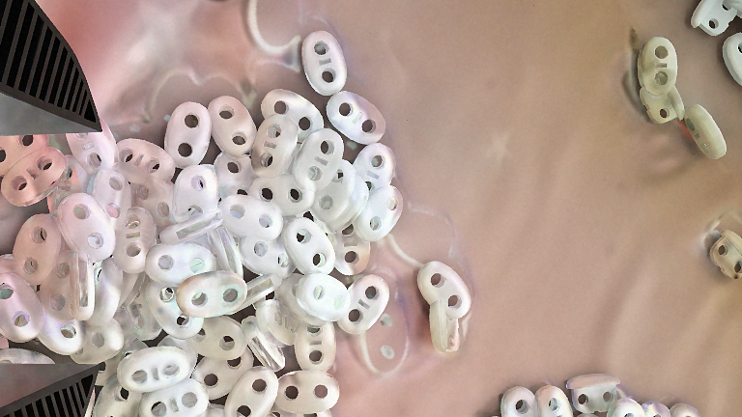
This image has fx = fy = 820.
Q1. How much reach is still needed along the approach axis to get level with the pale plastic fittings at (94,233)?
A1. 7.8 centimeters more.

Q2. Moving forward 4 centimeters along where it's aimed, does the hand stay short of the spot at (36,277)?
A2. yes

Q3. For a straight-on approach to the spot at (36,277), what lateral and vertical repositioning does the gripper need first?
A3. Go 4.7 centimeters to the left and 1.0 centimeters down.

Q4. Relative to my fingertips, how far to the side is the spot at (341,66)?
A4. Approximately 4.4 centimeters to the right.

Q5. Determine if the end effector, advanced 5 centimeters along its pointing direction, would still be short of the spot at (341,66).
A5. yes

